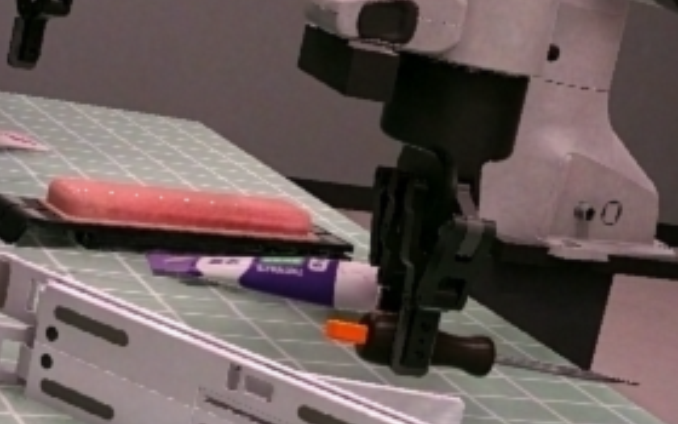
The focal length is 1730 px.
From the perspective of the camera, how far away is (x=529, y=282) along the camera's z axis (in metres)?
1.477

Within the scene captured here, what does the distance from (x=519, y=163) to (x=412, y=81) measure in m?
0.568

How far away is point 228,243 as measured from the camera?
1225mm

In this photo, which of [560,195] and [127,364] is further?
[560,195]

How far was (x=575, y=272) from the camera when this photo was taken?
1495mm

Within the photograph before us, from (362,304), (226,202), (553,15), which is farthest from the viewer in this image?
(226,202)

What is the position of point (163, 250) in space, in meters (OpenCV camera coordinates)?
(-0.120, 0.027, 1.196)

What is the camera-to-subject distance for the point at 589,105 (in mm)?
1476

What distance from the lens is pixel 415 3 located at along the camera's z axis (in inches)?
35.01

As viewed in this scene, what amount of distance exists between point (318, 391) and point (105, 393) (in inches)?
4.67

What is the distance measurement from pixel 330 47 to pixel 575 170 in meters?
0.600

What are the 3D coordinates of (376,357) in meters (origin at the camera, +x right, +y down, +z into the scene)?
(0.021, 0.080, 0.953)

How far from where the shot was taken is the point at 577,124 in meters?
1.474

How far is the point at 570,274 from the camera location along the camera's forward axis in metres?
1.494

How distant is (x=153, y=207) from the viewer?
1.188 m

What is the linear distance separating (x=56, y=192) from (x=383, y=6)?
0.367m

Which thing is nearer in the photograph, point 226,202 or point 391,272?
point 391,272

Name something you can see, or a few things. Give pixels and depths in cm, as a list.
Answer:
- pink rounded block [129,199]: 117.8 cm
